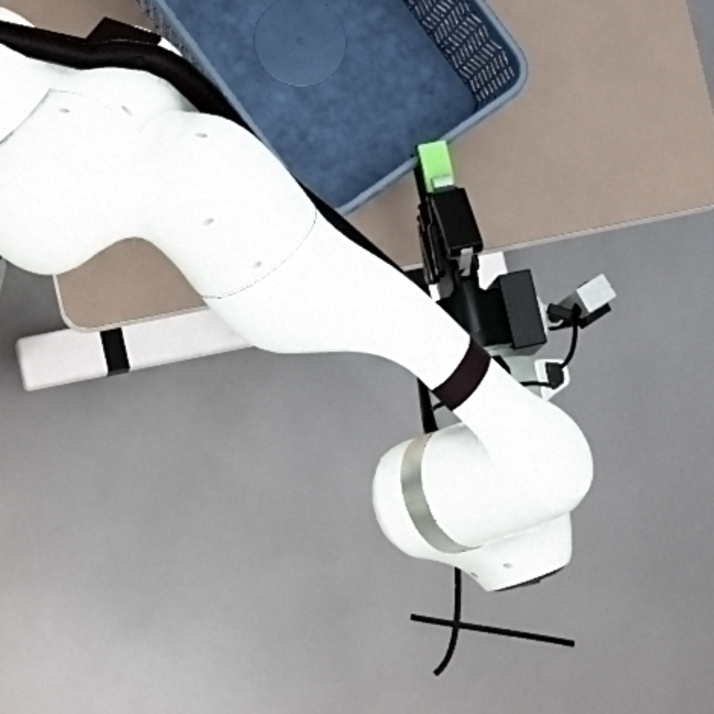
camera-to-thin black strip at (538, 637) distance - 4.43 m.
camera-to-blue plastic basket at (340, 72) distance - 3.48 m.
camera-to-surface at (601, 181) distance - 3.59 m.
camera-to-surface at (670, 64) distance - 3.62 m.
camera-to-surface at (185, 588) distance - 4.39 m.
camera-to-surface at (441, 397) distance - 3.14 m.
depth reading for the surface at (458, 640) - 4.42 m.
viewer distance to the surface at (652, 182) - 3.60 m.
